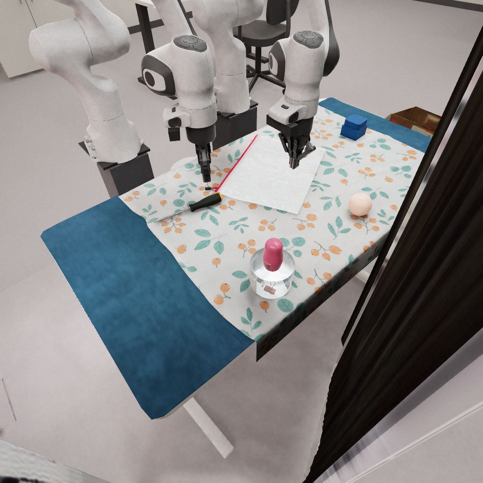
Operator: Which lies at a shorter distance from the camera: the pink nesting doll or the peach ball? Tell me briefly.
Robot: Going with the pink nesting doll.
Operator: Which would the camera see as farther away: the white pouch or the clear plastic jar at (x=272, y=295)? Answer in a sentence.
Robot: The white pouch, it's more distant.
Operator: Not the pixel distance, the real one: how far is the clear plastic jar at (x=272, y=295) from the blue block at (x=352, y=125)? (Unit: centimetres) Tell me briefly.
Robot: About 72.5 centimetres apart.
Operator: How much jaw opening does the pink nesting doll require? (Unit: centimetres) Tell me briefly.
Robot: About 4.0 centimetres.
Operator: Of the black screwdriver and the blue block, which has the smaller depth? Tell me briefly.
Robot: Going with the black screwdriver.
